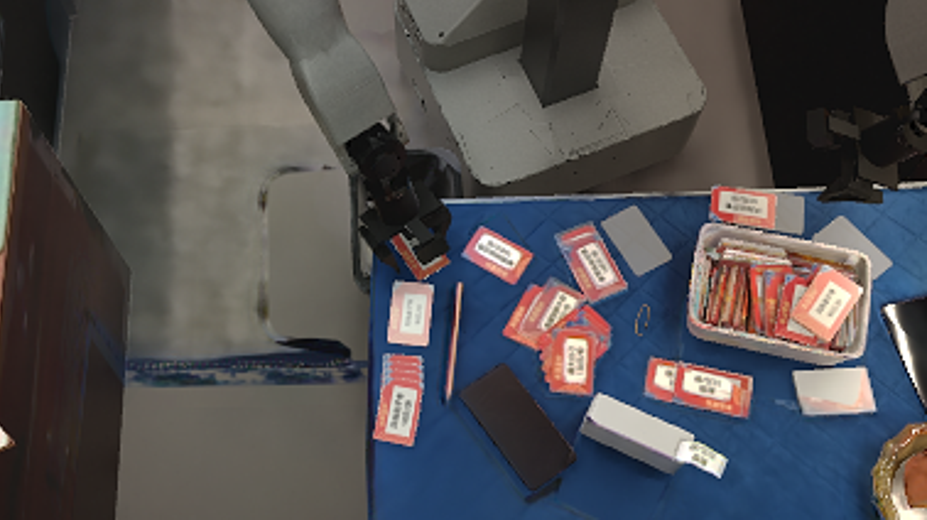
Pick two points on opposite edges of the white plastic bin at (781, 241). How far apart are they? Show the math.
Physical size ≈ 16.0 cm
Edge pixels: (769, 352), (792, 238)
Apparent size = sqrt((792 - 769)^2 + (352 - 238)^2) = 116 px
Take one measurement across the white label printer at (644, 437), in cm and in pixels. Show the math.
Physical size ≈ 17.7 cm
Edge pixels: (588, 411), (722, 473)
Apparent size = sqrt((722 - 588)^2 + (473 - 411)^2) = 148 px
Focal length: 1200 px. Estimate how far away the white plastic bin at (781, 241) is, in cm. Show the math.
Distance = focal length * physical size / apparent size = 1200 * 16.0 / 116 = 165.5 cm
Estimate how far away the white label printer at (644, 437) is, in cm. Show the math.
Distance = focal length * physical size / apparent size = 1200 * 17.7 / 148 = 143.5 cm
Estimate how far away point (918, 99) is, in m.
1.444
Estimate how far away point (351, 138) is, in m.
1.568
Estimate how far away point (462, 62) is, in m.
2.437
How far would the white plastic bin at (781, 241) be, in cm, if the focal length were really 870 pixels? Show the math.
Distance = focal length * physical size / apparent size = 870 * 16.0 / 116 = 120.0 cm
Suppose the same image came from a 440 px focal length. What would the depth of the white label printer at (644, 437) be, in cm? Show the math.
Distance = focal length * physical size / apparent size = 440 * 17.7 / 148 = 52.6 cm
